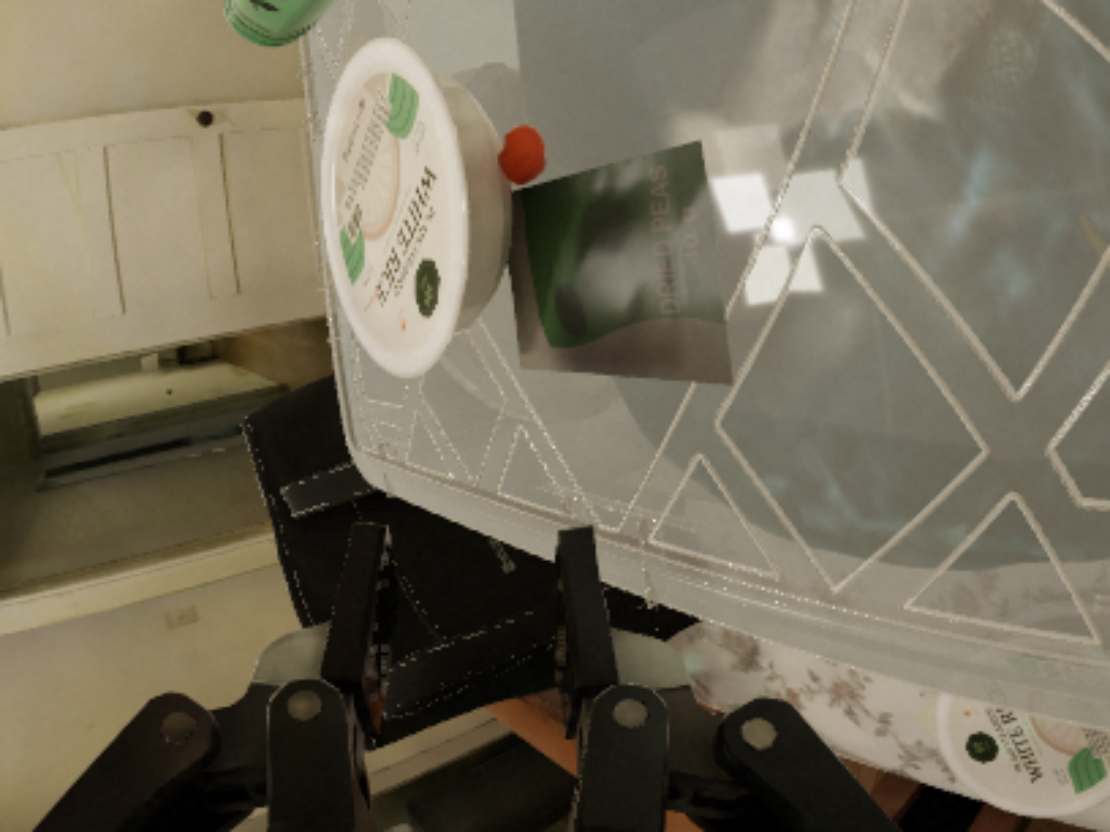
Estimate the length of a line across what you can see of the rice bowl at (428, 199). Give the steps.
Actual span ≈ 12.3 cm
Edges: (416, 49), (416, 377)
Apparent span = 377 − 49 = 328 px
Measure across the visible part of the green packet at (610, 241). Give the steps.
Actual span ≈ 6.6 cm
Edges: (602, 166), (626, 377)
Apparent span = √((626 − 602)² + (377 − 166)²) = 212 px
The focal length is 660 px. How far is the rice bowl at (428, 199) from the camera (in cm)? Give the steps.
Depth = focal length × actual span ÷ apparent span = 660 × 12.3 ÷ 328 = 24.8 cm
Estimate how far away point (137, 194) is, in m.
1.727
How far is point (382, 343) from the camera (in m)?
0.282
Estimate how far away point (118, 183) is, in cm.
169.3
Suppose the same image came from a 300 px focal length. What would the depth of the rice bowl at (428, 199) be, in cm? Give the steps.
Depth = focal length × actual span ÷ apparent span = 300 × 12.3 ÷ 328 = 11.2 cm
